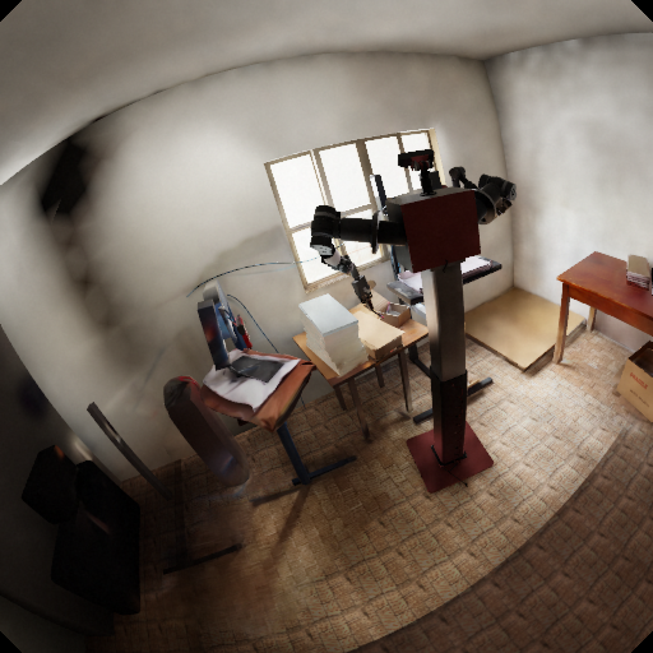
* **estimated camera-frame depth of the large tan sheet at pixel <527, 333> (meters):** 2.47
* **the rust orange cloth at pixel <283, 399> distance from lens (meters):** 1.33
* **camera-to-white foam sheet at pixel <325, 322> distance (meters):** 1.59
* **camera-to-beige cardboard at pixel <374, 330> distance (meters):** 1.86
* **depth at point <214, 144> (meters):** 1.64
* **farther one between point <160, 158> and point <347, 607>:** point <160, 158>
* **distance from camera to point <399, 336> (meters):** 1.75
